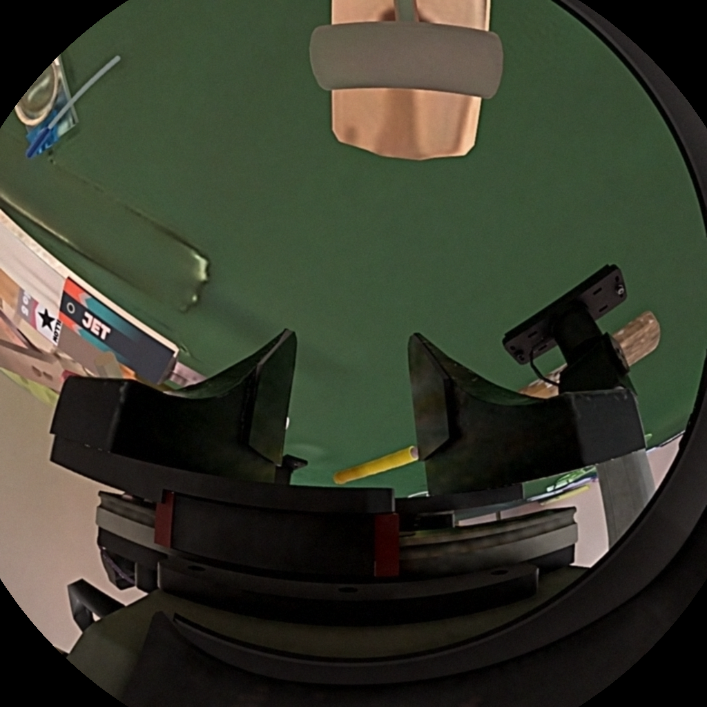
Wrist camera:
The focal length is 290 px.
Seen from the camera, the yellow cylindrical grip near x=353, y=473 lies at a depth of 76cm.
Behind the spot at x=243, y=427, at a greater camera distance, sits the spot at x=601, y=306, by 20cm.
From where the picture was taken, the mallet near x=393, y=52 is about 10cm away.
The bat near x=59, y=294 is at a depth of 28cm.
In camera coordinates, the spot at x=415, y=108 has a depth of 15cm.
